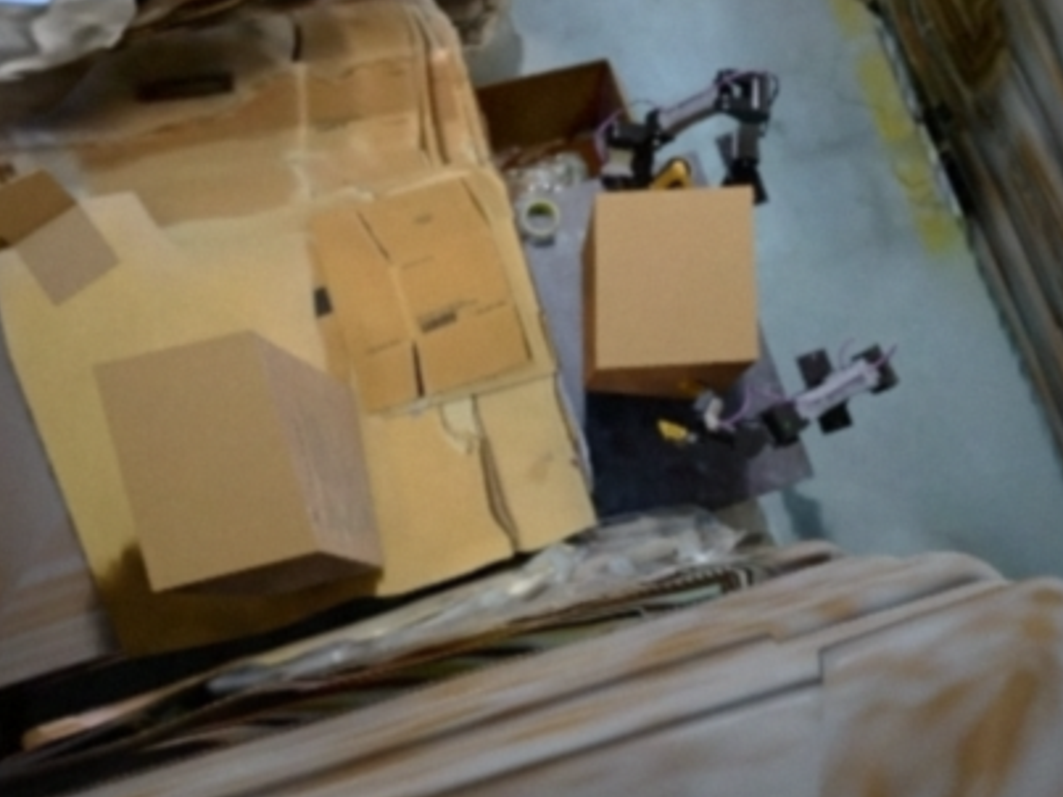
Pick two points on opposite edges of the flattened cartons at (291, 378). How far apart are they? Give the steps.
Real size ≈ 139.9 cm
Endpoints: (191, 32), (355, 599)
Size in the image = √((355 − 191)² + (599 − 32)²) = 590 px
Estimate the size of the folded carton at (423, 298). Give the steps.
Real size ≈ 47.6 cm
Endpoints: (393, 195), (450, 387)
Size in the image = √((450 − 393)² + (387 − 195)²) = 200 px
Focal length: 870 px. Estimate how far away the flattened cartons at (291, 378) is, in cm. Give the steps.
Depth = focal length × real size ÷ size in the image = 870 × 139.9 ÷ 590 = 206.3 cm
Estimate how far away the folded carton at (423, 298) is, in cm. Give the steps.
Depth = focal length × real size ÷ size in the image = 870 × 47.6 ÷ 200 = 207.1 cm
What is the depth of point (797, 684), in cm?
78.8
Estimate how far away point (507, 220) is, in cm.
208.3
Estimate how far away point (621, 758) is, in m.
0.758
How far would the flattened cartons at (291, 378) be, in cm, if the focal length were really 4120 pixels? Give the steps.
Depth = focal length × real size ÷ size in the image = 4120 × 139.9 ÷ 590 = 976.9 cm
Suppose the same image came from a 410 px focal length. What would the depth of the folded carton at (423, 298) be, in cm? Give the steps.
Depth = focal length × real size ÷ size in the image = 410 × 47.6 ÷ 200 = 97.6 cm
